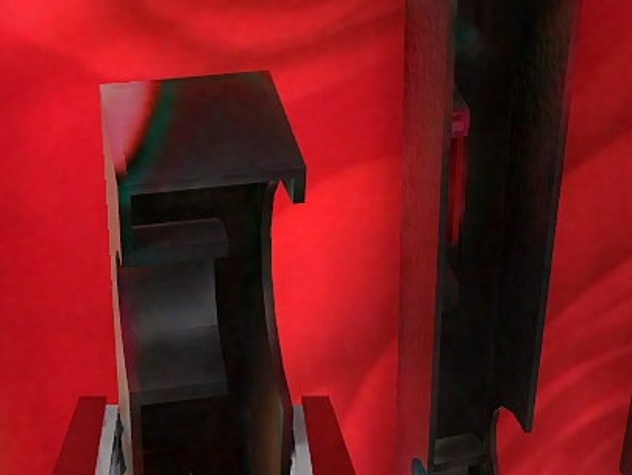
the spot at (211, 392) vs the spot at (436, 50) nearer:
the spot at (211, 392)
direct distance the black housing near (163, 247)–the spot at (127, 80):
0.08 metres
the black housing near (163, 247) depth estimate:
0.16 metres
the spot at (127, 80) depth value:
0.23 metres
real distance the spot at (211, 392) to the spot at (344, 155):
0.09 metres
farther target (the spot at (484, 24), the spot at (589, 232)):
the spot at (589, 232)
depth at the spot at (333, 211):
0.27 metres
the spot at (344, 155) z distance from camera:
0.26 metres
